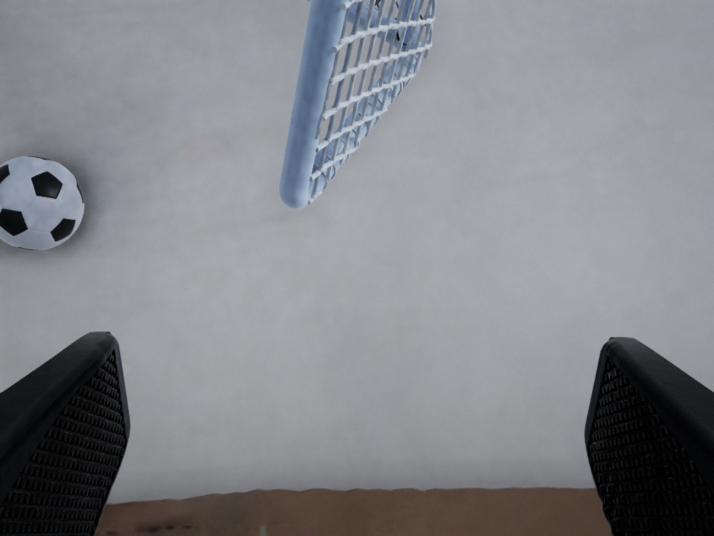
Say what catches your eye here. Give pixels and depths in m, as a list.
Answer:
- goal (302,169): 0.187 m

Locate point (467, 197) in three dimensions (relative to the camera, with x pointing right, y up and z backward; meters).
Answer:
(0.043, 0.028, -0.288)

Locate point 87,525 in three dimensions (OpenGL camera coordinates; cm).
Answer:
(-4.0, -3.8, -10.8)

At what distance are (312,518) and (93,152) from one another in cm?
16.5

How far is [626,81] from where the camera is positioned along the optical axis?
0.967 feet

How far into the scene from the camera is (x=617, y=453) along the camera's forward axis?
0.11 meters

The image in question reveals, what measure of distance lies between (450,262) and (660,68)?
0.12 metres

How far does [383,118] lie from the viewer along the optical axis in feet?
0.96

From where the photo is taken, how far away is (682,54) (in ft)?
0.97

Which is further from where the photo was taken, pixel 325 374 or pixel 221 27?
pixel 221 27

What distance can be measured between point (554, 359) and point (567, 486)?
46 millimetres

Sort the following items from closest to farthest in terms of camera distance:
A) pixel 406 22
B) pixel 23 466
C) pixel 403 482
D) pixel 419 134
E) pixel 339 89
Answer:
pixel 23 466 → pixel 339 89 → pixel 406 22 → pixel 403 482 → pixel 419 134

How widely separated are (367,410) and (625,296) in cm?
10.7

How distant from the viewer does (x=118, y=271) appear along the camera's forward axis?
0.29m

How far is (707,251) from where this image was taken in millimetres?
283

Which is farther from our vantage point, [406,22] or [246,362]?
[246,362]

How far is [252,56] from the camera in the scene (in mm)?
299

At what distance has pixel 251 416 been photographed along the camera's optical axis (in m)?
0.28
